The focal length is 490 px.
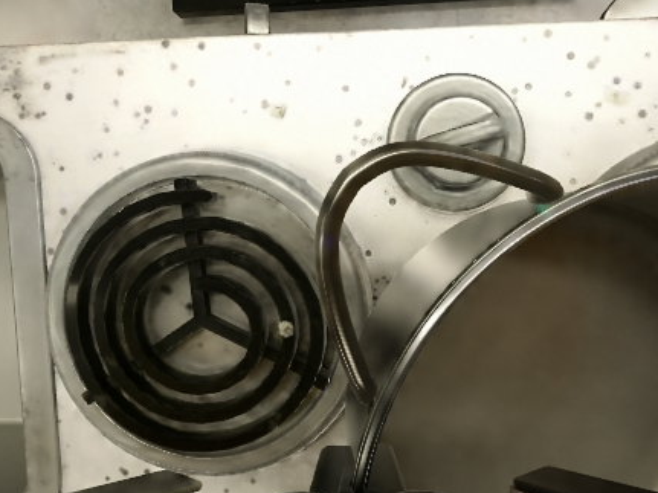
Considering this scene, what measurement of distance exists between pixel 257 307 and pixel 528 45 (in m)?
0.15

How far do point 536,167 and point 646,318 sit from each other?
70 mm

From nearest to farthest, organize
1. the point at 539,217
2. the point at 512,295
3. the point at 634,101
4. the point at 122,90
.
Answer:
the point at 539,217, the point at 512,295, the point at 634,101, the point at 122,90

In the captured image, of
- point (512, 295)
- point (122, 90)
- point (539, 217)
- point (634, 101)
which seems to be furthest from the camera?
point (122, 90)

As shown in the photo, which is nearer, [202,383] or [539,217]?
[539,217]

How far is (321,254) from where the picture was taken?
84 mm

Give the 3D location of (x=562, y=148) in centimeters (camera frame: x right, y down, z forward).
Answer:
(9.2, -3.8, 18.9)

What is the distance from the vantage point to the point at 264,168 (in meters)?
0.19

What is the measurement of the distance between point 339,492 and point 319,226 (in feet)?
0.14

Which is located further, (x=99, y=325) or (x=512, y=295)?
(x=99, y=325)

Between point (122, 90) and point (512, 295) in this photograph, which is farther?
point (122, 90)

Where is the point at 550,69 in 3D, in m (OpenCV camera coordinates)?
(0.086, -0.069, 0.187)

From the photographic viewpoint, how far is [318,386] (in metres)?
0.19

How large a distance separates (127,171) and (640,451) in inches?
8.13

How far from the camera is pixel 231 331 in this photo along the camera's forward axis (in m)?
0.20

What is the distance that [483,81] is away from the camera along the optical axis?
184 mm

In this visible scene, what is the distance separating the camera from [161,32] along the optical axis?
2.561 feet

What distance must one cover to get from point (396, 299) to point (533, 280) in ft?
0.18

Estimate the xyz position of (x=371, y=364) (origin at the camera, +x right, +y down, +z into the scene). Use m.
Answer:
(0.009, 0.025, 0.105)

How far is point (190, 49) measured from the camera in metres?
0.20

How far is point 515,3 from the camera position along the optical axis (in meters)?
0.71

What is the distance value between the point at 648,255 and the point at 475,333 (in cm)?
5.8

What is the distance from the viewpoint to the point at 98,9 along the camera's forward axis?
789 mm
